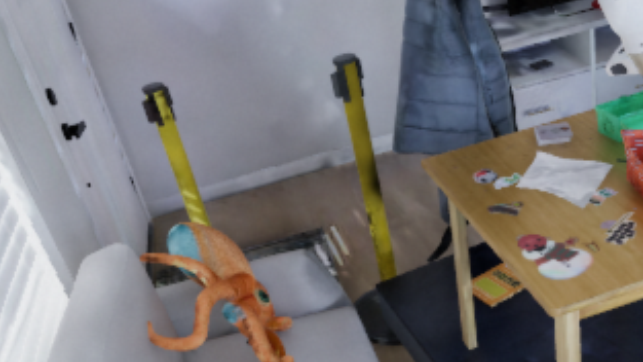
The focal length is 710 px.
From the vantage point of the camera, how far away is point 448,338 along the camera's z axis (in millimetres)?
1835

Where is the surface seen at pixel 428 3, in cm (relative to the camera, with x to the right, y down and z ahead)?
(27.1, -44.2, 178.6)

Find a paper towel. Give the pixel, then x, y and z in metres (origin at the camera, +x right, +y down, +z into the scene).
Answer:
[574,182], at (0.495, 0.002, 1.361)

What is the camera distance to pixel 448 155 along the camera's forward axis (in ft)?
5.191

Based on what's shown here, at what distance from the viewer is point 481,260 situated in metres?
2.112

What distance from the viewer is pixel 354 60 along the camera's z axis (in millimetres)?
2151

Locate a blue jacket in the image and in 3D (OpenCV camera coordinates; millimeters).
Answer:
(438, 54), at (299, -317, 1794)

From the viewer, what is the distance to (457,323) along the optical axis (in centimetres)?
187.9

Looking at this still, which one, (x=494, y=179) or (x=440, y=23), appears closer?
(x=494, y=179)

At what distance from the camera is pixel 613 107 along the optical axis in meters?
1.510

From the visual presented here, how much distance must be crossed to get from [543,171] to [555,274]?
350 mm

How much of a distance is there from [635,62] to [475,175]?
42.8 cm

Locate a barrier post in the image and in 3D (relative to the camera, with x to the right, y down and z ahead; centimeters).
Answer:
(187,186), at (-45.9, 2.0, 247.6)

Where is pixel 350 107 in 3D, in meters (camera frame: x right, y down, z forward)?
(0.094, -0.225, 2.206)

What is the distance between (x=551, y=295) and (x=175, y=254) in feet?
3.835

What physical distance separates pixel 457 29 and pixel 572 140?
0.464 m

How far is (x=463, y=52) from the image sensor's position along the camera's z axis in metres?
1.815

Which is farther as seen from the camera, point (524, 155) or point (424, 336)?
point (424, 336)

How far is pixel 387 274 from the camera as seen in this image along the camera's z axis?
2472mm
